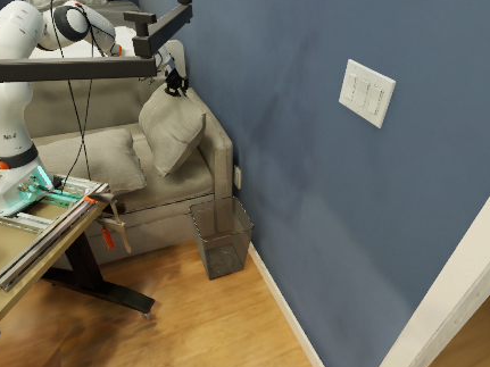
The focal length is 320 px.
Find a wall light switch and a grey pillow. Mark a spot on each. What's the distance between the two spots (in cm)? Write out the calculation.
Wall light switch: pixel (387, 85), depth ~ 71.9 cm
Grey pillow: pixel (181, 116), depth ~ 148.0 cm
Offset across the image ~ 64.9 cm
Depth offset = 148.0 - 71.9 = 76.1 cm
Total distance = sqrt(offset across the image**2 + depth offset**2) = sqrt(64.9**2 + 76.1**2) = 100.0 cm
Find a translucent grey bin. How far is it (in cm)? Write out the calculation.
Position in the image: (225, 249)
Opposite edges: (217, 198), (234, 272)
Size in pixels = sqrt((234 - 217)**2 + (272 - 198)**2) = 76 px
Physical size ~ 40.9 cm
Distance from the camera = focal length * physical size / size in pixels = 320 * 40.9 / 76 = 172.2 cm
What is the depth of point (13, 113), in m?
0.872
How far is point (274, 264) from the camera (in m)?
1.612
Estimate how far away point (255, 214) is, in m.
1.697
